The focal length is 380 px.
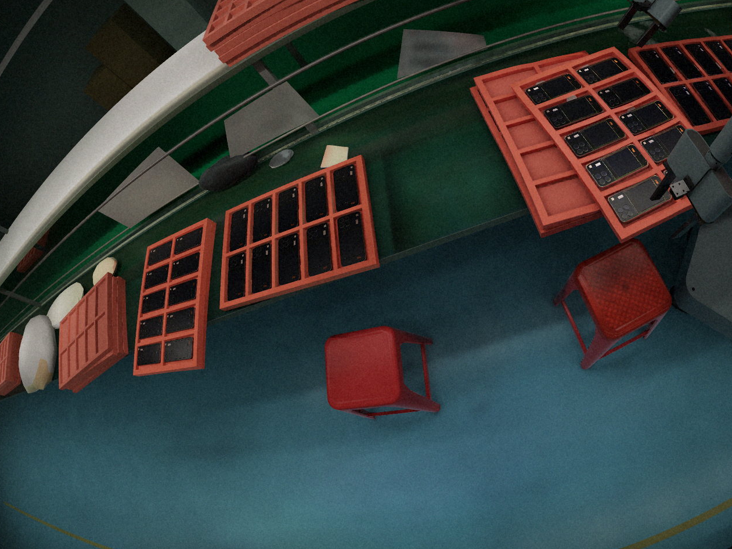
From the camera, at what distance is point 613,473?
1.158 m

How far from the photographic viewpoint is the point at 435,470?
1.466 m

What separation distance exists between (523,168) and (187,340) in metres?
1.164

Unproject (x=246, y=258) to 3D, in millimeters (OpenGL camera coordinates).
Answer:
(-394, 53, -1217)

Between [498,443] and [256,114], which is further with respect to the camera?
[498,443]

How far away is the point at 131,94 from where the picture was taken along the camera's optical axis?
136.3 cm

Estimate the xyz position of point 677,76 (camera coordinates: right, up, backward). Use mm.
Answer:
(999, 631, -808)

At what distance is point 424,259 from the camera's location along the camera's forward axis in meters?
1.833

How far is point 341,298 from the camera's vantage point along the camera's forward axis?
1947mm

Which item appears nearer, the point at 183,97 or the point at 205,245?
the point at 183,97

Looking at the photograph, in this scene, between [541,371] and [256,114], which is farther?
[541,371]

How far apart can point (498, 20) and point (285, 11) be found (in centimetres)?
82.4

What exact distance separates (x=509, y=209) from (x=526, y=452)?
1.028 metres

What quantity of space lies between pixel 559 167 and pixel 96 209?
5.755 feet

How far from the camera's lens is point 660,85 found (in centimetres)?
82.1

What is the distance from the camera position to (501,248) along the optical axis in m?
1.690

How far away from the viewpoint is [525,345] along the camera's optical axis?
59.14 inches
